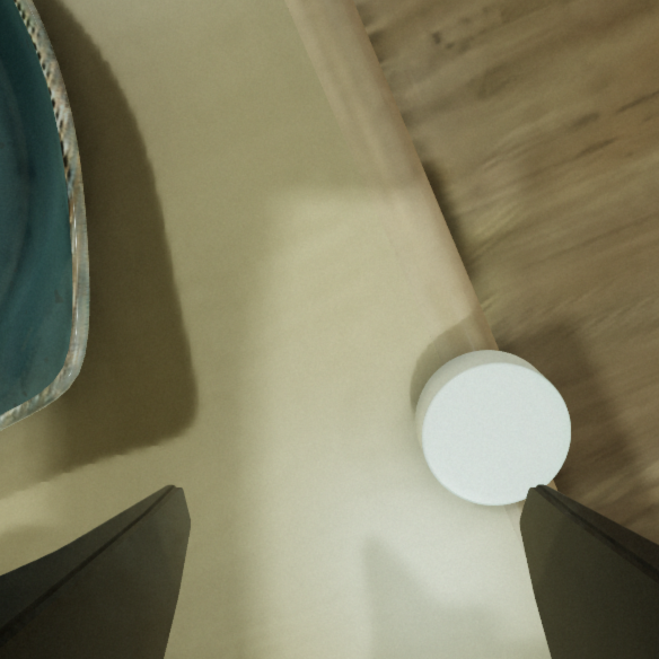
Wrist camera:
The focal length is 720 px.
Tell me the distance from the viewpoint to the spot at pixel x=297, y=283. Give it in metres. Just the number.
0.220
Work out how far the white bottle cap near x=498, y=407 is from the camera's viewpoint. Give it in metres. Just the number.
0.209
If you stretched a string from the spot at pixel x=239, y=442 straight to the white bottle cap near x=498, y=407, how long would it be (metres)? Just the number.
0.081
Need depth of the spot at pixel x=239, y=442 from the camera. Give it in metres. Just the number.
0.230
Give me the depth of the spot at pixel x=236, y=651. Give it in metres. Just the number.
0.243
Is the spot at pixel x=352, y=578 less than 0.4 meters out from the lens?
yes
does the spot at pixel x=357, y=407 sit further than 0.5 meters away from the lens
no
